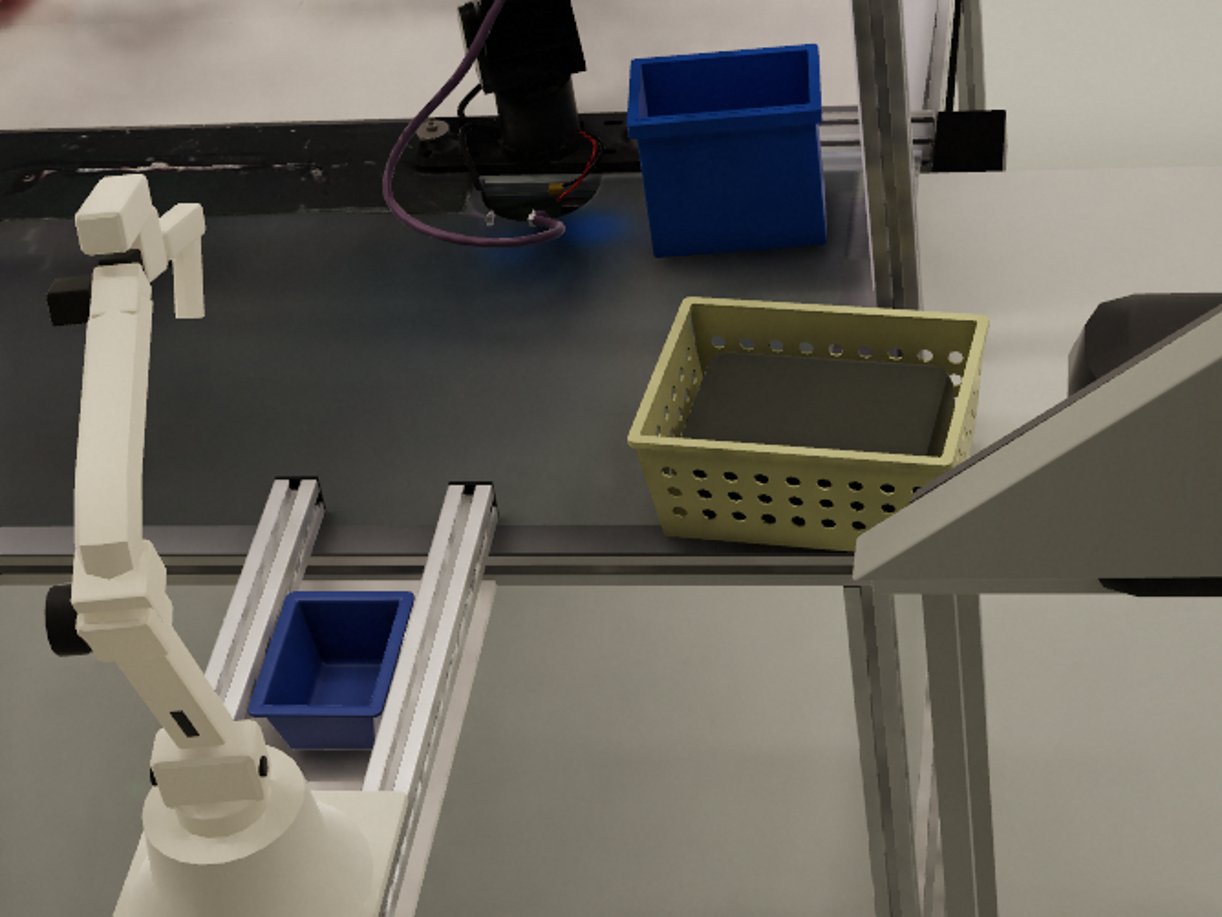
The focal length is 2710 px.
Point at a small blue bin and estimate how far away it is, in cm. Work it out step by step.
Pixel: (344, 647)
Opposite edges: (304, 750), (350, 591)
Size in the image = √((350 - 304)² + (750 - 591)²) = 166 px
Physical size ≈ 10.7 cm
Distance = focal length × physical size / size in the image = 2710 × 10.7 / 166 = 174.7 cm
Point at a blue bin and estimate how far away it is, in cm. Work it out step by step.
Pixel: (694, 123)
Opposite edges: (720, 51), (736, 252)
Size in the image = √((736 - 720)² + (252 - 51)²) = 202 px
Physical size ≈ 14.9 cm
Distance = focal length × physical size / size in the image = 2710 × 14.9 / 202 = 199.9 cm
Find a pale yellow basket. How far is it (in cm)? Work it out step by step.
Pixel: (745, 462)
Opposite edges: (636, 415), (972, 436)
Size in the image = √((972 - 636)² + (436 - 415)²) = 337 px
Physical size ≈ 21.5 cm
Distance = focal length × physical size / size in the image = 2710 × 21.5 / 337 = 172.9 cm
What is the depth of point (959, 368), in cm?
179.8
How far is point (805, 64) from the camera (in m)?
2.007
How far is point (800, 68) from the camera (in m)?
2.009
